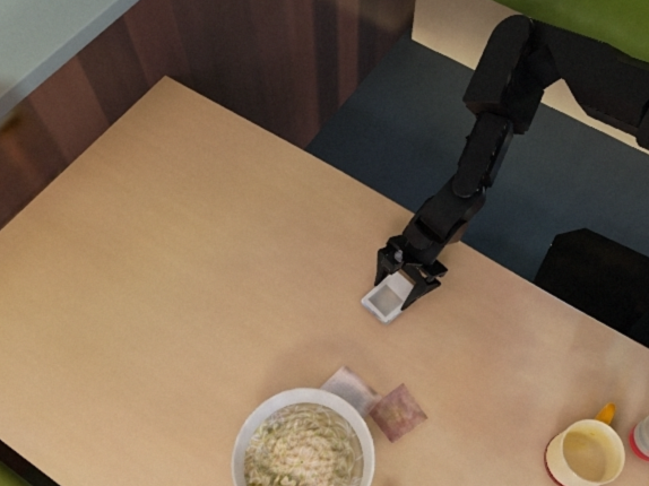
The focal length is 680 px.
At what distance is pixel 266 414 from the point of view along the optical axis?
1.04m

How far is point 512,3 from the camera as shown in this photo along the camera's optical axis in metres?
2.10

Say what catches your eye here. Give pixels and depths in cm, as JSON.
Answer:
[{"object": "cream mug", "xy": [597, 465], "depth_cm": 105.0}, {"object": "bottle", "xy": [647, 437], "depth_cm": 100.3}, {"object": "white bowl", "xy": [319, 468], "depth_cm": 99.4}]

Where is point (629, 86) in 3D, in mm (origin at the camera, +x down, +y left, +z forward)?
(-219, -428, 932)

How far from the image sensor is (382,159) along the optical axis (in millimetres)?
2270

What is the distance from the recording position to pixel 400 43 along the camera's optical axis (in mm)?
2529

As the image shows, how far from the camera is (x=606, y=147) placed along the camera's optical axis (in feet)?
7.45

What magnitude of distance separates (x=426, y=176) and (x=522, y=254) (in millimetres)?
406

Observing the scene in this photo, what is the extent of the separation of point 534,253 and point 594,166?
41.3cm

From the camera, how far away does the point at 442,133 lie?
7.602 feet

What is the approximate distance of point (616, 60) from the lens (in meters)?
0.96

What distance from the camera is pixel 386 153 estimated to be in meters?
2.28

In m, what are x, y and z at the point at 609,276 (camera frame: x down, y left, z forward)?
(0.088, -0.756, 1.752)

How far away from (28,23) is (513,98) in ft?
2.79
